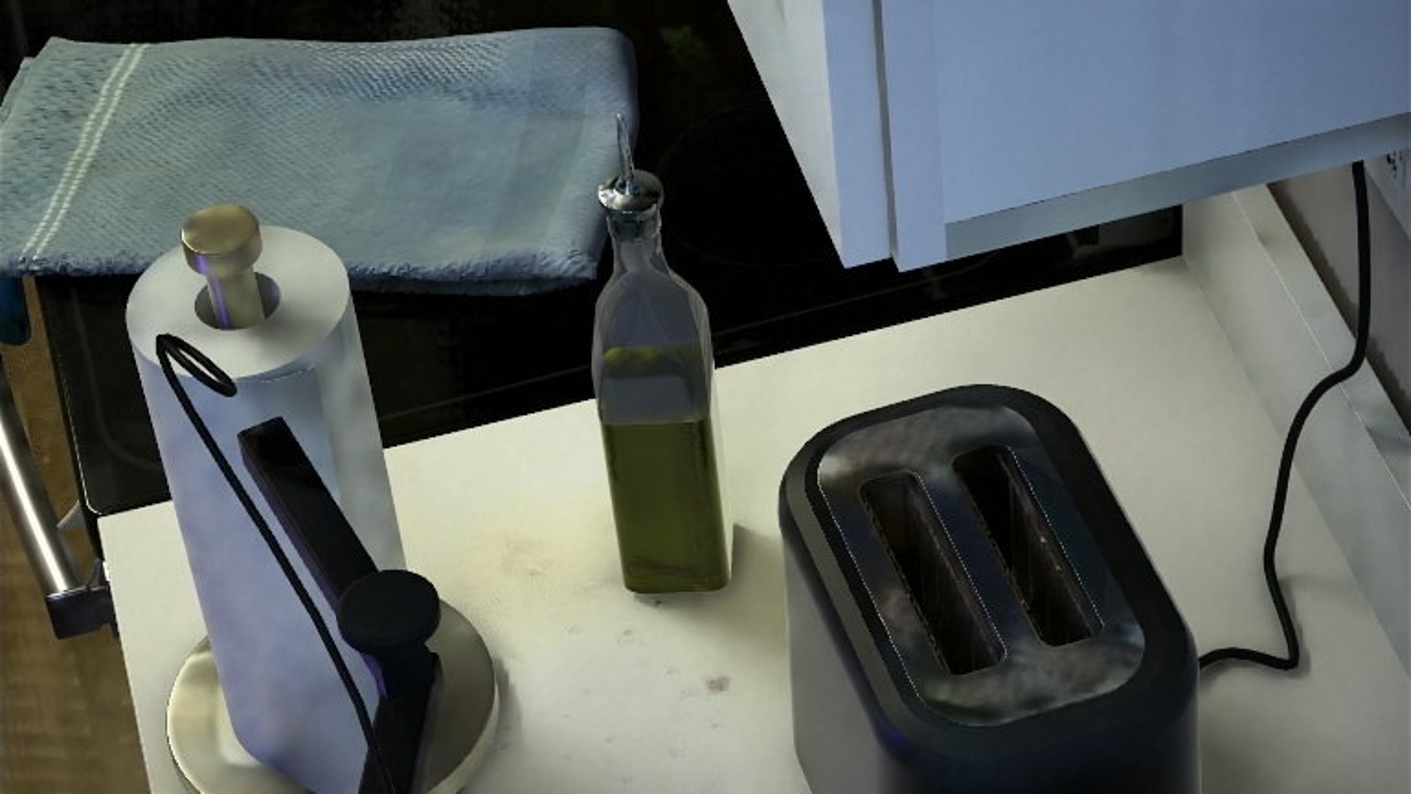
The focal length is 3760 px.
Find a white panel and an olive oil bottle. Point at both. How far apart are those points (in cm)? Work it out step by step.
White panel: at (827, 48), depth ≈ 136.8 cm
Olive oil bottle: at (642, 394), depth ≈ 187.2 cm
Difference in the image plane ≈ 14.7 cm
Depth difference = 187.2 − 136.8 = 50.4 cm
Distance = √(difference in the image plane² + depth difference²) = √(14.7² + 50.4²) = 52.5 cm
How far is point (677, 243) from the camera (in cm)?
217.5
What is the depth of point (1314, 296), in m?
1.938
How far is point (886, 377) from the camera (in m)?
2.081
